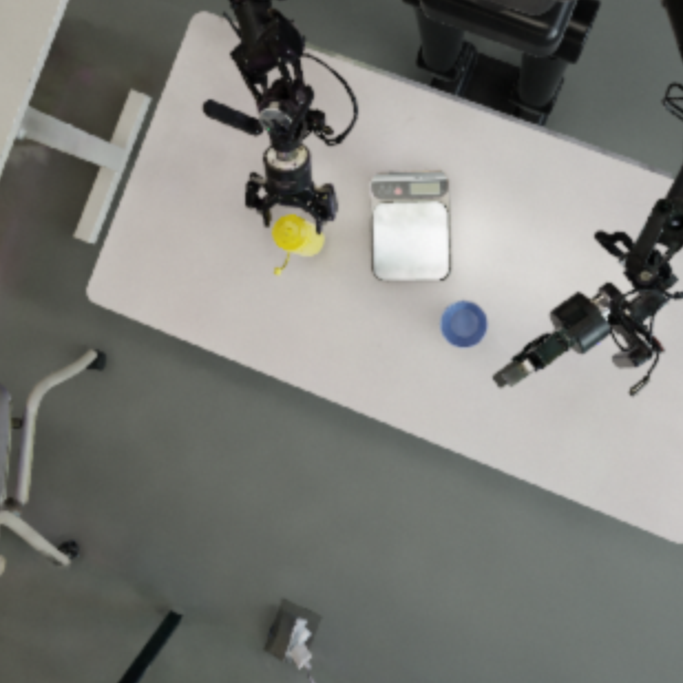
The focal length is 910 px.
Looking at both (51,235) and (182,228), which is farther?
(51,235)

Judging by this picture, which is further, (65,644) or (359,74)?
(65,644)

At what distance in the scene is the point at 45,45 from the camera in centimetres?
176.3

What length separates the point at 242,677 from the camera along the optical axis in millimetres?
2518

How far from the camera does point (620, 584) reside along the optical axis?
2.362m

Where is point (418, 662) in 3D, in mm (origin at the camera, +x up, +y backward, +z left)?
(-833, -2446, -203)

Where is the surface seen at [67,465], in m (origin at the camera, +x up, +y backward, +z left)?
(-0.338, -2.571, 0.756)

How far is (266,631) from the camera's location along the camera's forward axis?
2.503m

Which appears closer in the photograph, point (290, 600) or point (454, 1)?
point (454, 1)

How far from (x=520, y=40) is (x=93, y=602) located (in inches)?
74.12

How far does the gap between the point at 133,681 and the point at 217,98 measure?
144.0 cm

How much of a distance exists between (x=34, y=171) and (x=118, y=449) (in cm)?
81.5

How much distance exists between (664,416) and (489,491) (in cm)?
85.2

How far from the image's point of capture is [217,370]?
249.9 centimetres

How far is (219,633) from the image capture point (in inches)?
99.31

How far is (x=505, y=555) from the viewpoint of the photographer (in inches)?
94.59

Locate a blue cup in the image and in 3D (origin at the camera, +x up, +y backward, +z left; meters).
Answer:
(458, 330), at (0.021, -1.654, -0.214)

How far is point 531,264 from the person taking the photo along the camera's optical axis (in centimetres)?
163.6
